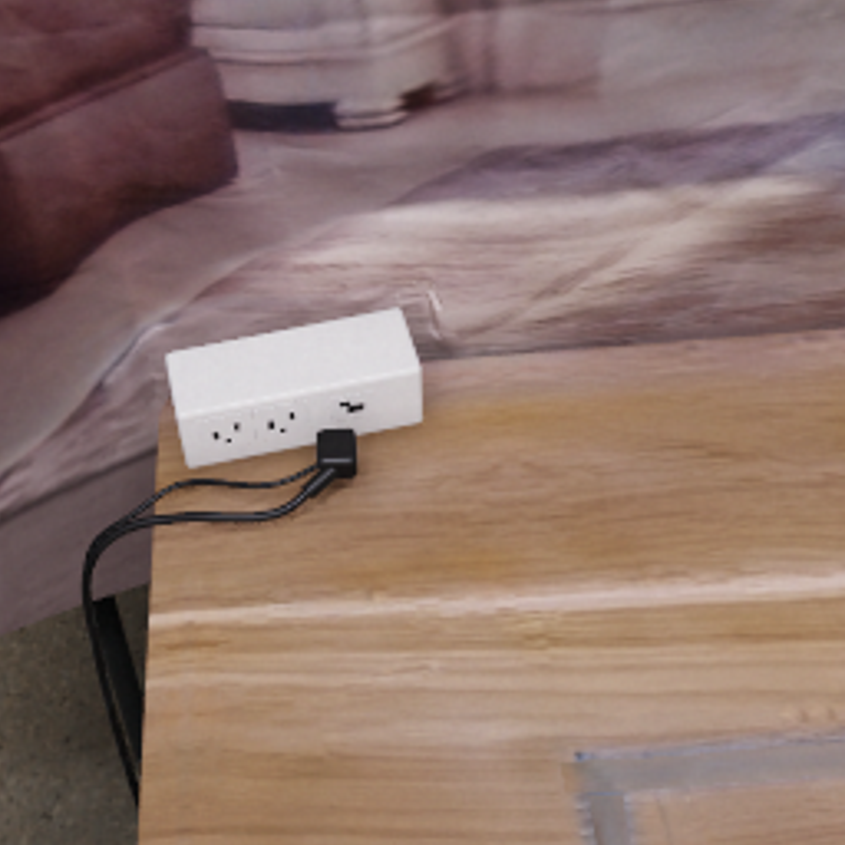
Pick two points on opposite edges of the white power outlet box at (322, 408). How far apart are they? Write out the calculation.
Actual span ≈ 13.5 cm
Edges: (181, 436), (422, 389)
Span in pixels = √((422 − 181)² + (436 − 389)²) = 246 px
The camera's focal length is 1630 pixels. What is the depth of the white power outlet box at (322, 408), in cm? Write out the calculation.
Distance from the camera = focal length × actual span / span in pixels = 1630 × 13.5 / 246 = 89.5 cm
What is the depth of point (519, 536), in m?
0.86
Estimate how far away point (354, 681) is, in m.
0.81
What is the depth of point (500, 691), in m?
0.80
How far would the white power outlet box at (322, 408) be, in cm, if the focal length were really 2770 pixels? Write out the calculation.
Distance from the camera = focal length × actual span / span in pixels = 2770 × 13.5 / 246 = 152.0 cm
